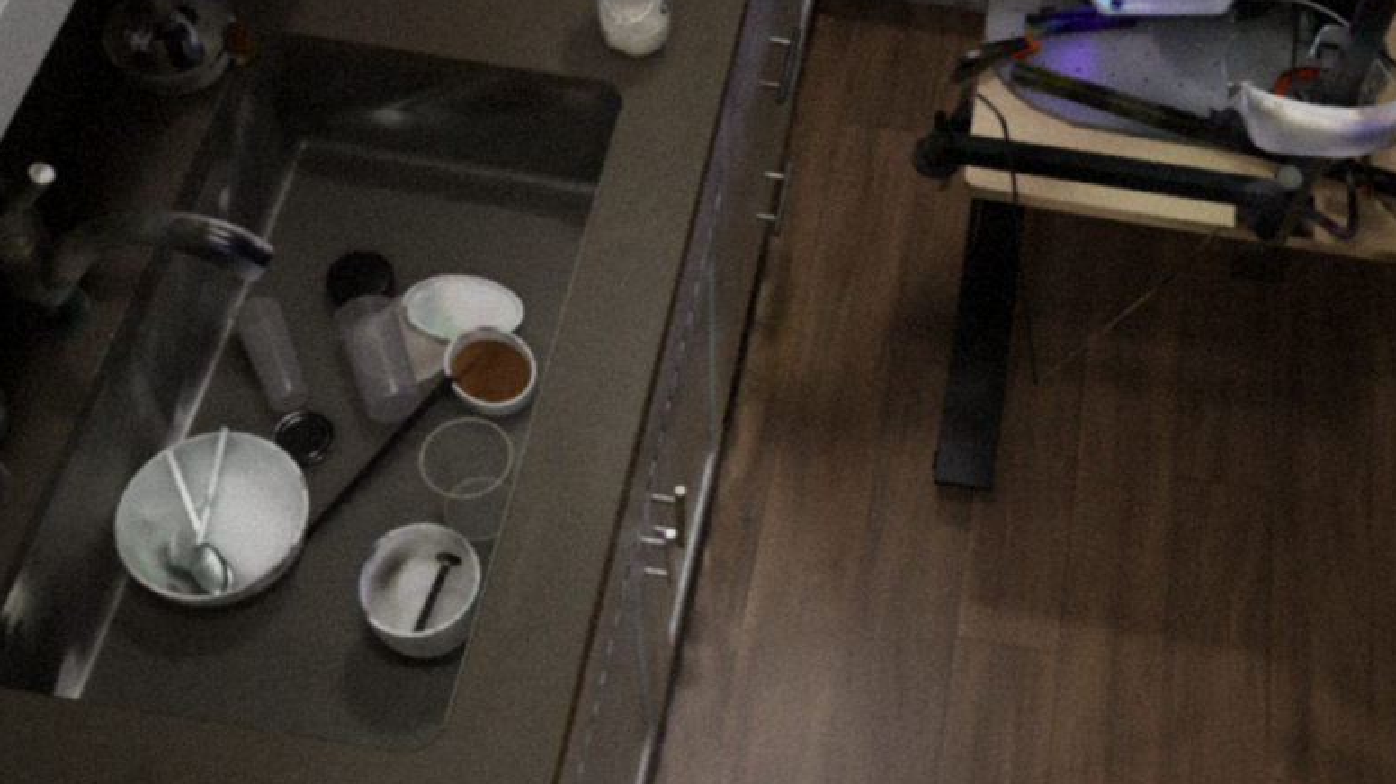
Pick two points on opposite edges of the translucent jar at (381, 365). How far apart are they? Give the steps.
Actual size ≈ 13.3 cm
Edges: (359, 296), (399, 418)
Apparent size = √((399 − 359)² + (418 − 296)²) = 128 px
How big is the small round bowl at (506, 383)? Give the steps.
Actual size ≈ 9.1 cm
Edges: (446, 371), (535, 371)
Apparent size = 535 − 446 = 89 px
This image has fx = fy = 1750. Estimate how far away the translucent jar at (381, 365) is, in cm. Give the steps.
Depth = focal length × actual size ÷ apparent size = 1750 × 13.3 ÷ 128 = 181.8 cm
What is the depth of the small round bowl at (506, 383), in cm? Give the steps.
Depth = focal length × actual size ÷ apparent size = 1750 × 9.1 ÷ 89 = 178.9 cm
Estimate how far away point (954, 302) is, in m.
2.812
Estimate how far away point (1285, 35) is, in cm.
207.8
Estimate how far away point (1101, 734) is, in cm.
244.3
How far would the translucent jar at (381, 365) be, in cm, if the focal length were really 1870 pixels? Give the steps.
Depth = focal length × actual size ÷ apparent size = 1870 × 13.3 ÷ 128 = 194.3 cm
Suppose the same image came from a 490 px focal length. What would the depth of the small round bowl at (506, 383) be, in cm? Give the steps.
Depth = focal length × actual size ÷ apparent size = 490 × 9.1 ÷ 89 = 50.1 cm
